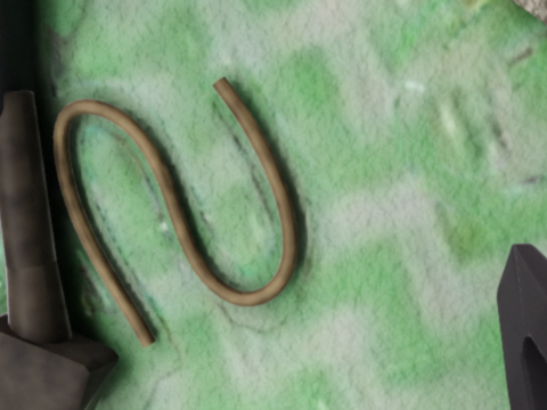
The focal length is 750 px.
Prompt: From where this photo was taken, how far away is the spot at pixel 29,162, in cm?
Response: Depth: 25.2 cm.

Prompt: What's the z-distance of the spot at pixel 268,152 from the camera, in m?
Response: Its depth is about 0.242 m.

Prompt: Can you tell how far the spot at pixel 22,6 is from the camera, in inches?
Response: Estimated at 9.9 in.

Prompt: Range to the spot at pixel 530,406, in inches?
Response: Roughly 4.5 in.

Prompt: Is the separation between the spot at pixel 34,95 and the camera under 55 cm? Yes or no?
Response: yes

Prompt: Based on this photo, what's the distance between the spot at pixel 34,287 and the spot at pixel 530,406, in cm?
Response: Approximately 18.4 cm.

